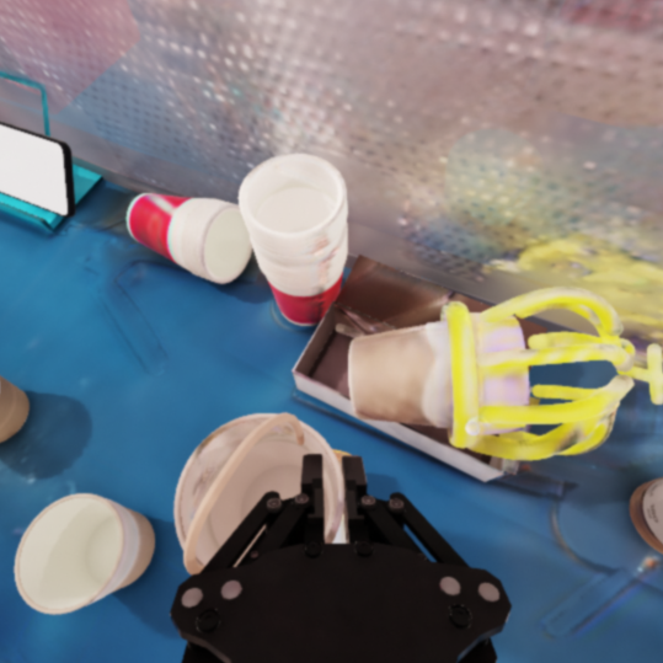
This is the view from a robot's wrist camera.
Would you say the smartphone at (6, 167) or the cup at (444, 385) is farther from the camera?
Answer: Comparing the smartphone at (6, 167) with the cup at (444, 385), the object at greater depth is the smartphone.
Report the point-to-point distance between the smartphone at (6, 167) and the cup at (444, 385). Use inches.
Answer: In the real scene, the smartphone at (6, 167) and the cup at (444, 385) are separated by 19.5 inches, point to point.
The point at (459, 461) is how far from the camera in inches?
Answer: Along the camera's viewing axis, the point at (459, 461) is 12.0 inches out.
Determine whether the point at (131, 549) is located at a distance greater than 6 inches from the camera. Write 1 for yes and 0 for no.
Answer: 1
